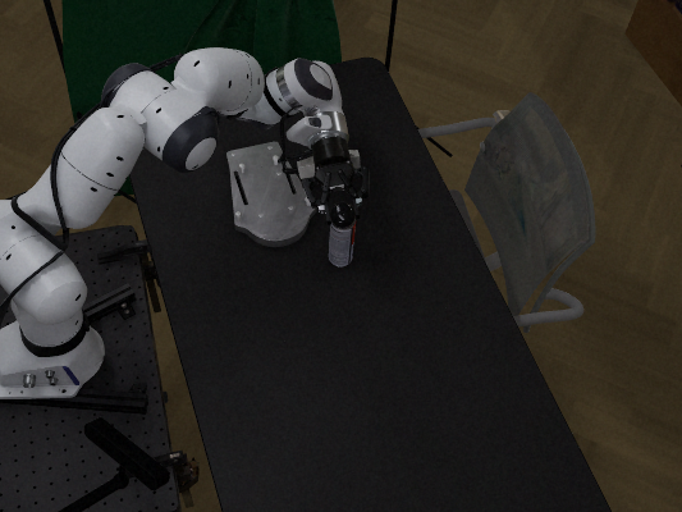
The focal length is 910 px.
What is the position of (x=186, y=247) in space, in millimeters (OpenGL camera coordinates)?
(-338, 18, -1990)

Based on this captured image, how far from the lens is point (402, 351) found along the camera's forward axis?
1873mm

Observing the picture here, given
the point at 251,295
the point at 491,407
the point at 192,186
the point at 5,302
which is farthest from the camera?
the point at 192,186

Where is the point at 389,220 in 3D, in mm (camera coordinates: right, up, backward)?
(110, 79, -2054)

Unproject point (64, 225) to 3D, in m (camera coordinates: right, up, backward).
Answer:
(-0.436, 0.047, -1.441)

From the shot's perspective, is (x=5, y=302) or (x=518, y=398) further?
(x=518, y=398)

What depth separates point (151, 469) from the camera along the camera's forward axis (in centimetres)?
143.1

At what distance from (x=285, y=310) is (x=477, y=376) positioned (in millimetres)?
420

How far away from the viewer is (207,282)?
6.378 feet

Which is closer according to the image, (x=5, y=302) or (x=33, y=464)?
(x=5, y=302)

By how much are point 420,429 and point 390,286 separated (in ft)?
1.086

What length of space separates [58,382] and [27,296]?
13.74 inches

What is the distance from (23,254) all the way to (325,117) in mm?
672

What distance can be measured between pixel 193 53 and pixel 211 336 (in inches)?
24.10

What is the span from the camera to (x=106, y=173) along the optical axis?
4.720 feet

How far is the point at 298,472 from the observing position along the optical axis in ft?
5.646

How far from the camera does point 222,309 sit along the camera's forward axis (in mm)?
1909

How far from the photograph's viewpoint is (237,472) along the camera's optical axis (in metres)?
1.716

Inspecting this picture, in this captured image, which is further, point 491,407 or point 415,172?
point 415,172

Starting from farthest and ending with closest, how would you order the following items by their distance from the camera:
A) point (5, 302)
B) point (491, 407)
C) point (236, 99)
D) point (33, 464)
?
1. point (491, 407)
2. point (33, 464)
3. point (236, 99)
4. point (5, 302)

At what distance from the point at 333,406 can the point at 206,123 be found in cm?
63.3

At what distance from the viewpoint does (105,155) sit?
4.680 feet

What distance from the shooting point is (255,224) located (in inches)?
79.02
